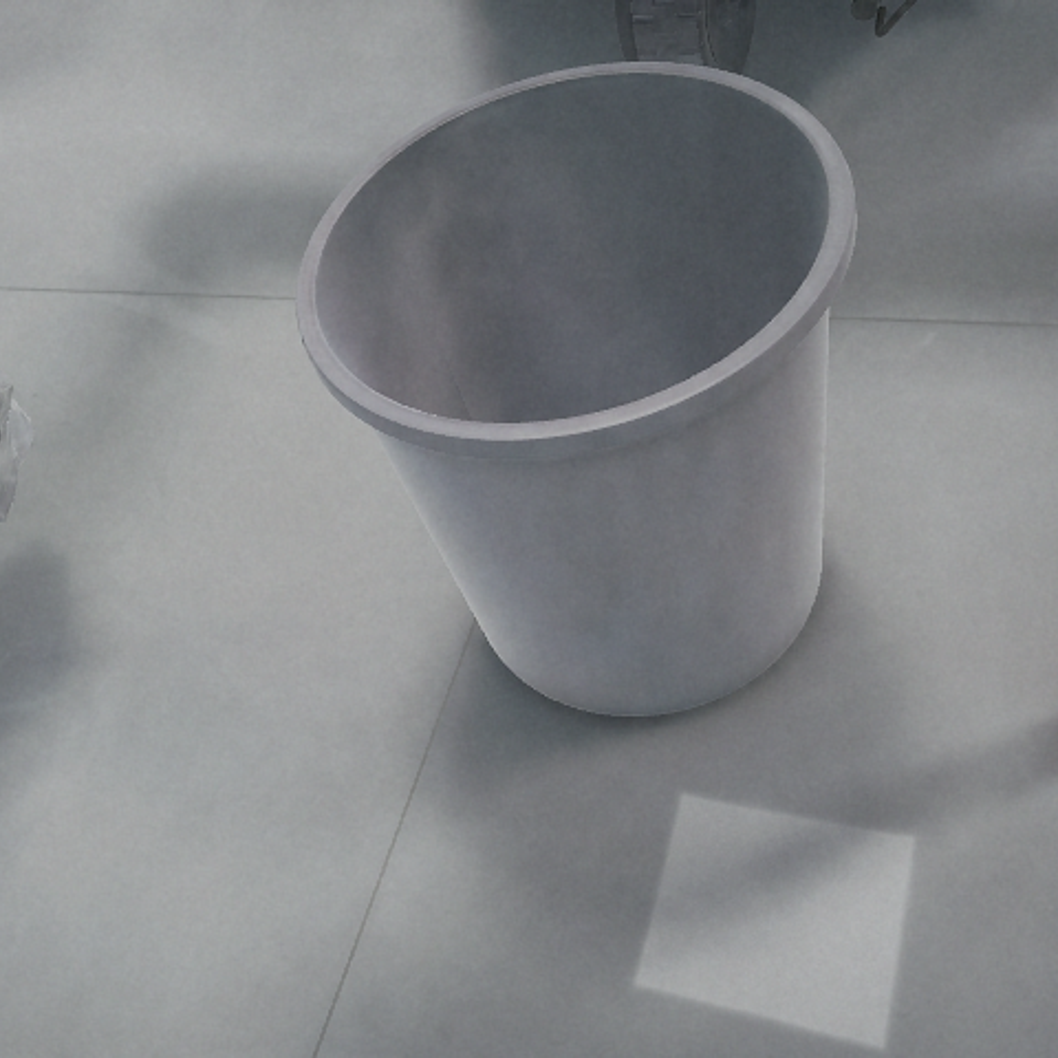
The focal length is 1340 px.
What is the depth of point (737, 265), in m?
0.647
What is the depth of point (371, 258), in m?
0.621
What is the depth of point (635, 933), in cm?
60.3
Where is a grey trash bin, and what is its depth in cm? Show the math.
Position in the image: (466, 316)
Edge pixels: (532, 687), (596, 63)
Apparent size = √((596 − 532)² + (687 − 63)²) = 627 px
Physical size ≈ 29.5 cm
Distance from the camera = focal length × physical size ÷ apparent size = 1340 × 29.5 ÷ 627 = 63.0 cm
